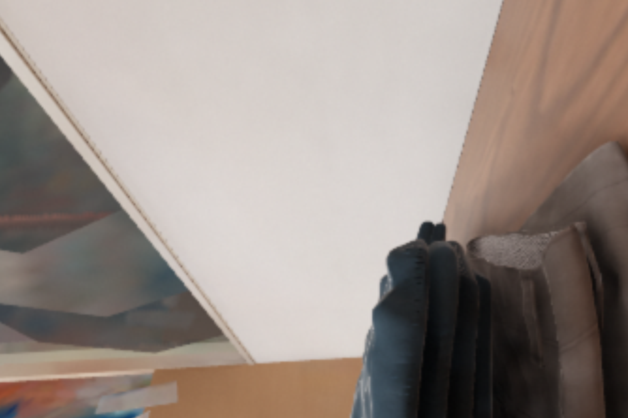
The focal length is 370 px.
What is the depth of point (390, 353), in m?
0.13
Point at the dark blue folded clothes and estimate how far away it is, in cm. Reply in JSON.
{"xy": [408, 362], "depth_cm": 12.5}
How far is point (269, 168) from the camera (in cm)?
39.4
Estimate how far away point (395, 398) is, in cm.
12.5
